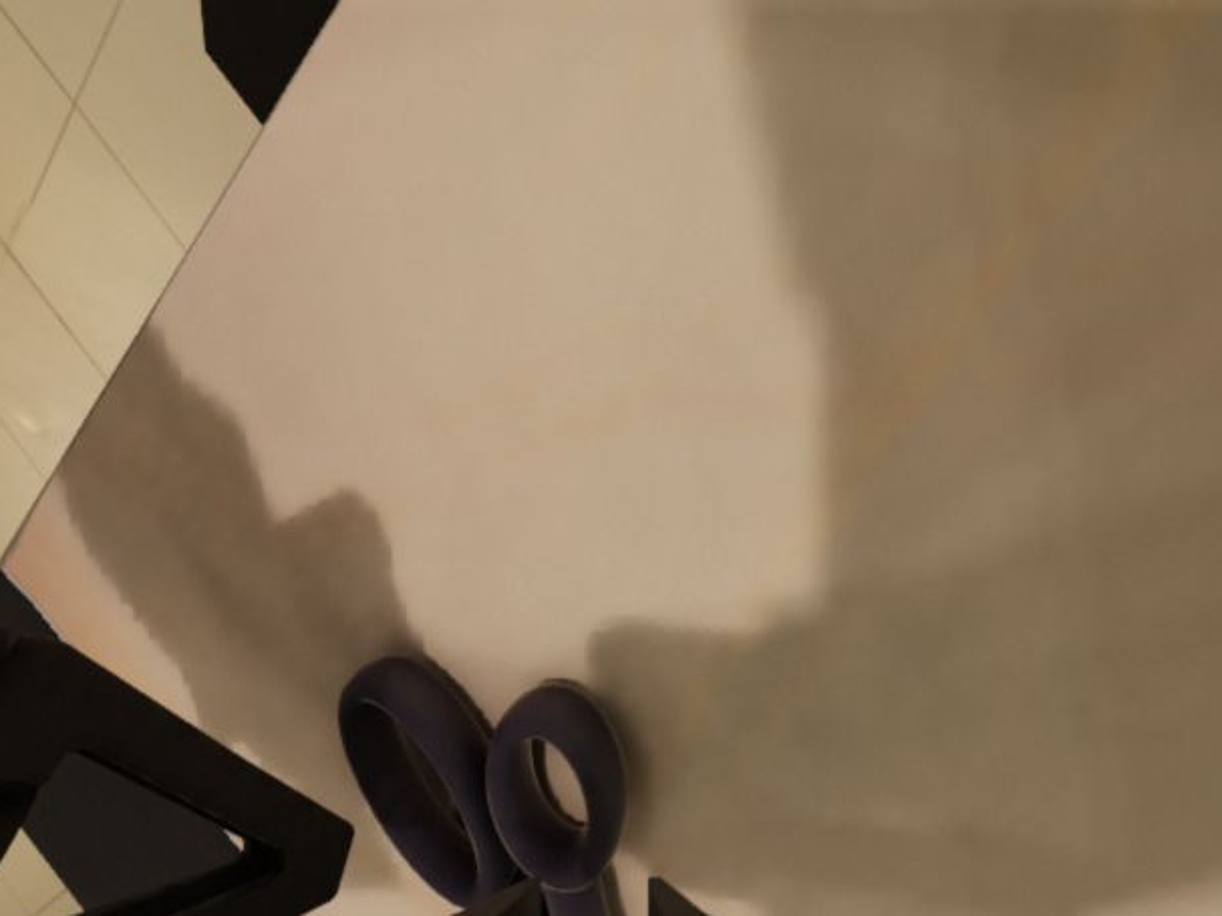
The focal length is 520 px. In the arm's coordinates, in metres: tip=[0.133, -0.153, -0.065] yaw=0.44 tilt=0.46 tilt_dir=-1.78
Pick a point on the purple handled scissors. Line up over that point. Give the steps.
Purple handled scissors: pixel (427, 838)
Where the gripper would land: (636, 795)
Error right in the picture: about -0.057 m
Error up in the picture: about -0.018 m
Picture right, in the arm's axes = (cos(yaw), sin(yaw)) = (cos(0.44), sin(0.44)) = (0.905, 0.426)
Picture up, in the arm's axes = (-sin(yaw), cos(yaw)) = (-0.426, 0.905)
Move = error right * picture right + error up * picture up = -0.057 * (0.905, 0.426) + (-0.018) * (-0.426, 0.905) = (-0.044, -0.041) m
Goal = tip + move = (0.133, -0.153) + (-0.044, -0.041) = (0.089, -0.194) m
Distance to move = sqrt((-0.044)^2 + (-0.041)^2) = 0.060 m
Lined up to begin with (within 0.02 m)? 0.060 >= 0.02, so no
